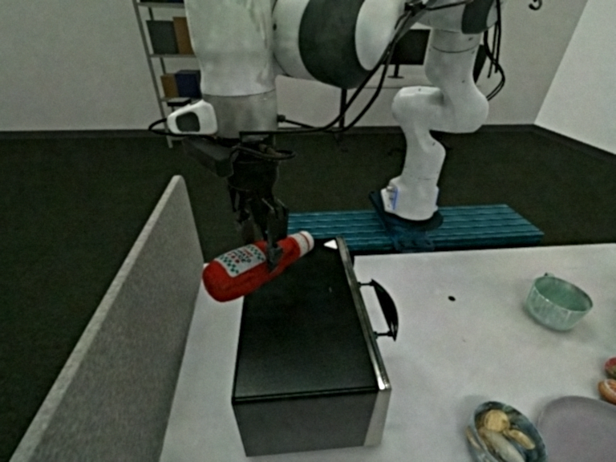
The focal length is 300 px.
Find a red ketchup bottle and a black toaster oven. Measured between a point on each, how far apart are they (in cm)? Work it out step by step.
Red ketchup bottle: pixel (232, 273), depth ≈ 43.4 cm
Black toaster oven: pixel (294, 370), depth ≈ 44.2 cm
Offset across the image ≈ 17.1 cm
Depth offset = 44.2 - 43.4 = 0.8 cm
Distance = √(offset across the image² + depth offset²) = √(17.1² + 0.8²) = 17.1 cm
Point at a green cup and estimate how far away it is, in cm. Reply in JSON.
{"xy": [553, 302], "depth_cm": 82.5}
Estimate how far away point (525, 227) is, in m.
1.153
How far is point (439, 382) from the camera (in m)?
0.641
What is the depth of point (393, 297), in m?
0.840
